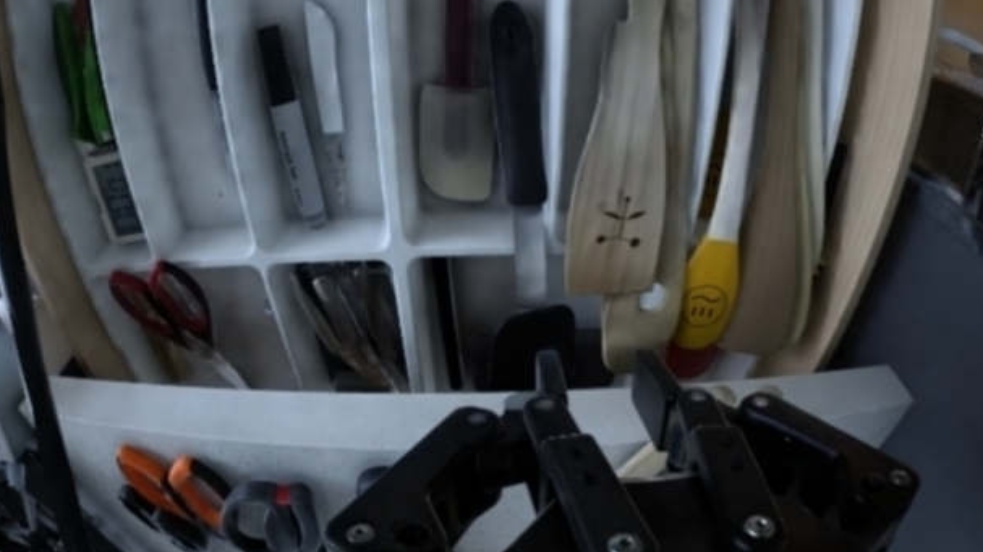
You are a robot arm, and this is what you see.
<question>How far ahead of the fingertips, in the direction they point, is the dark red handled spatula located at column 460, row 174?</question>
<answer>5.7 in along the approach axis.</answer>
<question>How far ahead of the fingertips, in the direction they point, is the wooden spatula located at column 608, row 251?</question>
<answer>4.7 in along the approach axis.</answer>
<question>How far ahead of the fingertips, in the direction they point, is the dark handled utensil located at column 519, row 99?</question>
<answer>4.5 in along the approach axis.</answer>
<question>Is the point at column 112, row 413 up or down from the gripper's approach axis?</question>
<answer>In the gripper's own frame, the vertical direction toward the point at column 112, row 413 is down.</answer>
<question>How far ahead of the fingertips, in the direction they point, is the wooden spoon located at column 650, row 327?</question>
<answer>5.2 in along the approach axis.</answer>
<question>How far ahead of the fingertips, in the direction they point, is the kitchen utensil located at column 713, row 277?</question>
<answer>5.0 in along the approach axis.</answer>
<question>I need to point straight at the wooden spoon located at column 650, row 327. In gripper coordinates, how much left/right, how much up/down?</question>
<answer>It's 2.6 in right and 1.2 in down in the gripper's frame.</answer>
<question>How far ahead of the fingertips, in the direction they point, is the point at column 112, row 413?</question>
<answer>1.6 in along the approach axis.</answer>
